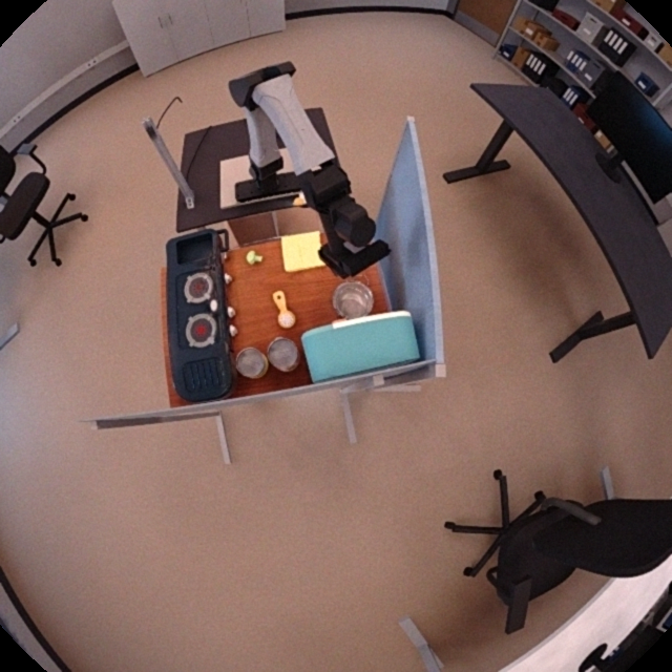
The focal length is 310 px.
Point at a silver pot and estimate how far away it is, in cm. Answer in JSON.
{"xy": [353, 293], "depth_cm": 76.4}
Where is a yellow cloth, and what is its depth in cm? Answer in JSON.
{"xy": [297, 249], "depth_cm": 77.3}
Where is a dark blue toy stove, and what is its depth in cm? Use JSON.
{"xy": [197, 340], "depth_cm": 67.6}
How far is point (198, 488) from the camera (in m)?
1.28
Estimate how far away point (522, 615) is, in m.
0.59
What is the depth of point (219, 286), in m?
0.71
